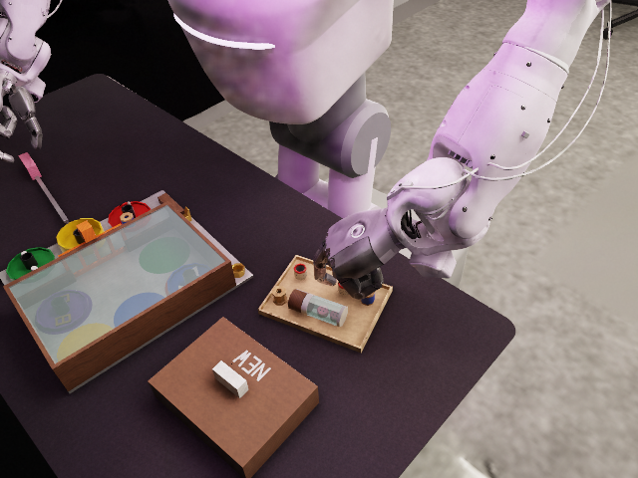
Operator: Using depth, how far is pixel 336,111 from the jar at 336,313?
A) 36 inches B) 19 inches
Robot: B
Operator: Using depth, how far is pixel 573,51 from the pink block at 25,156?
A) 21 inches B) 39 inches
Robot: B
Operator: Using depth, how far is the glass-topped box at 75,293 from the lid at 228,379?
A) 23 inches B) 11 inches
Robot: B
Operator: Using depth, how far is pixel 388,161 from pixel 291,178?
A) 358 inches B) 173 inches C) 40 inches D) 83 inches
Robot: C
Operator: Using depth, how far is pixel 527,359 from pixel 195,402?
A) 102 inches B) 47 inches C) 10 inches D) 22 inches
Robot: B
